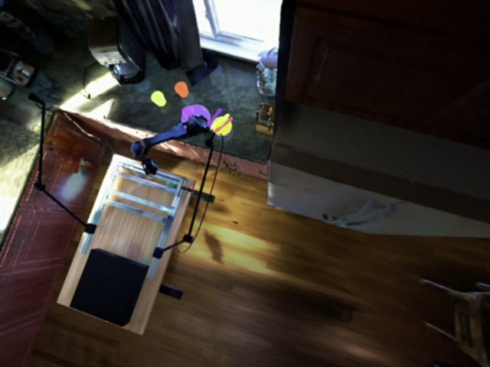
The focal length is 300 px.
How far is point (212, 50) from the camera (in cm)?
192.3
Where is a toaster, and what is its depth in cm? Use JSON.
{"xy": [9, 60], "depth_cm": 189.7}
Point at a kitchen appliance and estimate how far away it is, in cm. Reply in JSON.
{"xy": [129, 68], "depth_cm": 188.5}
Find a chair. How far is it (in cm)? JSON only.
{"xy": [474, 319], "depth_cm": 182.4}
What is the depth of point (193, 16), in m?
1.559
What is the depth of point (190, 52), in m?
1.798
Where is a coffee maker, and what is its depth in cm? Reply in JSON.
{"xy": [101, 34], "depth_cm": 167.6}
